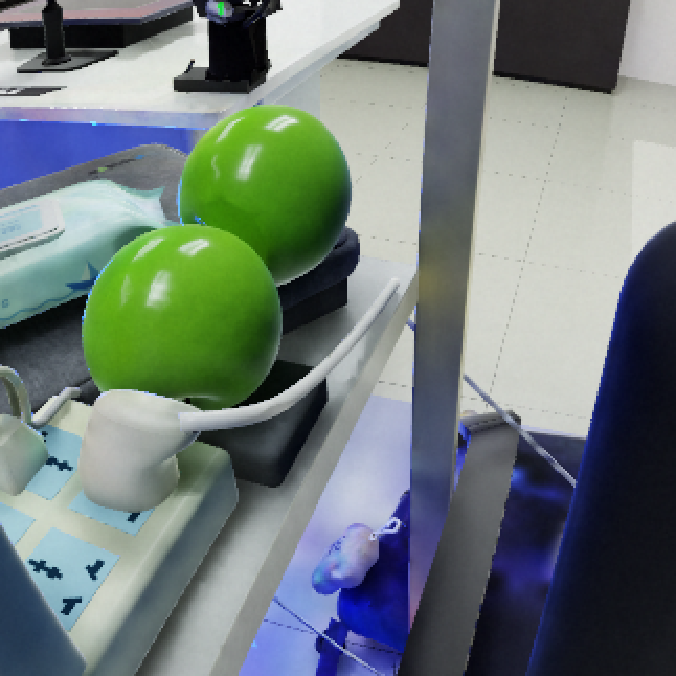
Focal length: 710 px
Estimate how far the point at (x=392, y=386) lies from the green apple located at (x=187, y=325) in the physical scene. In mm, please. 1263
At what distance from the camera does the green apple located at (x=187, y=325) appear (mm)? 239
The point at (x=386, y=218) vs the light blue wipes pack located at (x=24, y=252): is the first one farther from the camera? yes
